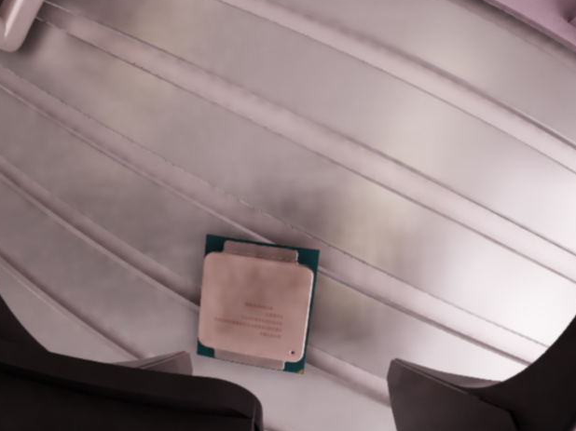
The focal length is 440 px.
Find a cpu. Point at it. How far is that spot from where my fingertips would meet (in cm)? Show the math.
Where the fingertips would meet: pixel (289, 367), depth ≈ 14.7 cm
Cpu: pixel (251, 286), depth ≈ 16.2 cm
Ahead = object depth - fingertip depth = 16.2 - 14.7 = 1.5 cm
Right of the fingertips ≈ -1.5 cm
Down from the fingertips ≈ -2.8 cm
Straight-line distance = sqrt(ahead^2 + right^2 + down^2) = sqrt(1.5^2 + (-1.5)^2 + (-2.8)^2) = 3.5 cm
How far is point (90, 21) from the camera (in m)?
0.191
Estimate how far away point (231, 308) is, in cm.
16.2
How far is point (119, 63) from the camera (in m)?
0.179
